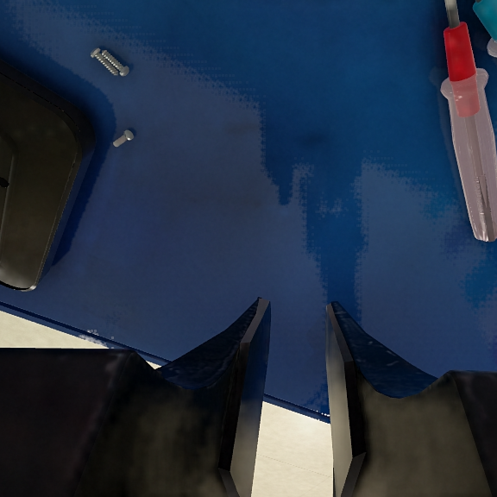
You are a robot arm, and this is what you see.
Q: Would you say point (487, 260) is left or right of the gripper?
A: In this image, point (487, 260) sits on the gripper's right.
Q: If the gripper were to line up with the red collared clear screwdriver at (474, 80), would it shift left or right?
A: Horizontally, the red collared clear screwdriver at (474, 80) is offset from the gripper to the right.
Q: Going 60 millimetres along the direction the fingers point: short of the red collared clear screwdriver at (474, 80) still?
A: no
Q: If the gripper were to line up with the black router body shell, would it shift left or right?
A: Relative to the end effector, the black router body shell falls on the left.
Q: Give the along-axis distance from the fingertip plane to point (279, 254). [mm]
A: Depth-wise, along the approach, point (279, 254) lies in front of the fingers by 41 millimetres.
